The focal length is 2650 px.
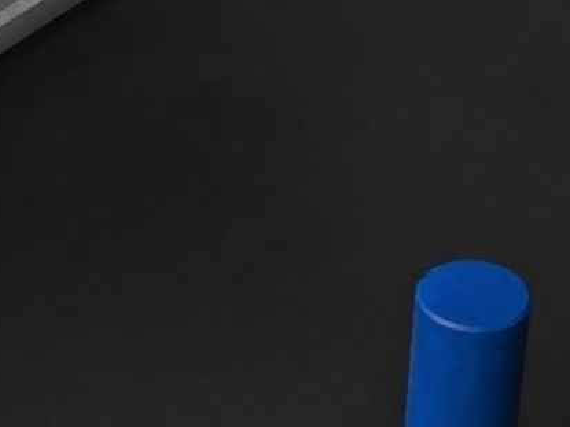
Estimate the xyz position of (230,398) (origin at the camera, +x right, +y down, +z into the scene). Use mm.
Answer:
(-9, 30, 422)

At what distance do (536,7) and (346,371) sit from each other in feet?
0.396

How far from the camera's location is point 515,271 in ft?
1.483

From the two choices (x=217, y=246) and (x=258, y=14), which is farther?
(x=258, y=14)

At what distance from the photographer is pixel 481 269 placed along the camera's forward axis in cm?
37.0

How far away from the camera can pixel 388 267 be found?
1.482 ft

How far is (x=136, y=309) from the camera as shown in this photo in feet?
1.443

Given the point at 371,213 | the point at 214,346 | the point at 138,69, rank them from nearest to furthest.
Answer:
the point at 214,346, the point at 371,213, the point at 138,69

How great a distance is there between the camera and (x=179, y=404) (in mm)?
421

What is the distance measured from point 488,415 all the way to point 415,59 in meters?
0.147

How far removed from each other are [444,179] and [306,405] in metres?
0.068

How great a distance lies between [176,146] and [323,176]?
0.028 m

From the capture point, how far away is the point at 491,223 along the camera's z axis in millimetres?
463

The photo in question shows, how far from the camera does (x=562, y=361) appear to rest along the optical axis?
433mm

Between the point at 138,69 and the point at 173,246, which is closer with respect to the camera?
the point at 173,246

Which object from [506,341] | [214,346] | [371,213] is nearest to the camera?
[506,341]

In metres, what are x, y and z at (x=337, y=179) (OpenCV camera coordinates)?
(0.009, -0.006, 0.472)

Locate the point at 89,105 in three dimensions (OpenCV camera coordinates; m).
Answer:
(-0.036, -0.020, 0.488)

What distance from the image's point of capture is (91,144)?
47.8cm

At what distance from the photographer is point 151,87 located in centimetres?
49.4

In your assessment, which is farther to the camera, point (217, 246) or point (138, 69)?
point (138, 69)

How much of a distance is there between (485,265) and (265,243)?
90mm

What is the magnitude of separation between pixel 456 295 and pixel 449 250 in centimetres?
9.1
